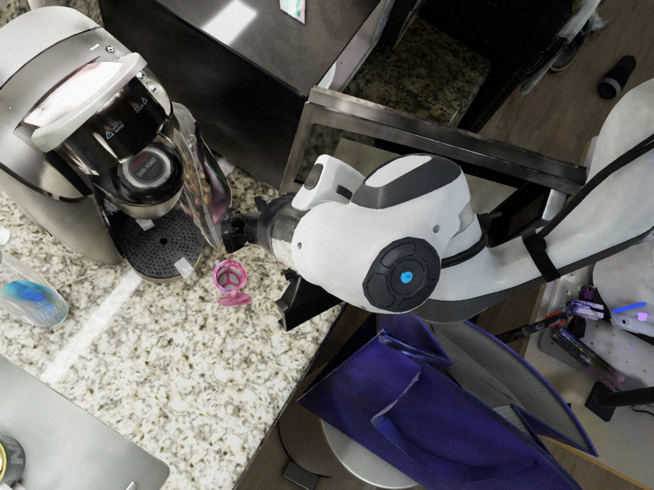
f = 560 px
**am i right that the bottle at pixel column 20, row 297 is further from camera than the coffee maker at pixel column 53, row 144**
yes

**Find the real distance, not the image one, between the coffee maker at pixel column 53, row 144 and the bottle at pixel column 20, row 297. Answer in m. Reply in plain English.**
About 0.235 m.

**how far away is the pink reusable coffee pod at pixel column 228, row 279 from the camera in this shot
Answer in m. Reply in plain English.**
Its depth is about 0.874 m.

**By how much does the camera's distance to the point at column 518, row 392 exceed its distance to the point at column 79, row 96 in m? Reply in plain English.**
The gap is 0.319 m.

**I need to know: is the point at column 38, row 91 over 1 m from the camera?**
no

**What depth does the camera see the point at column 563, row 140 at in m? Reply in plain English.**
It's about 2.234 m away.

